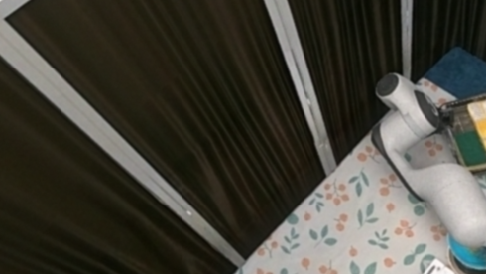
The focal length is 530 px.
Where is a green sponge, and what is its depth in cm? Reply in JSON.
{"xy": [467, 142], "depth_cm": 155.5}
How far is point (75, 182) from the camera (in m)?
1.086
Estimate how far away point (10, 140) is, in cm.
91.9
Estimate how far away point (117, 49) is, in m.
1.043
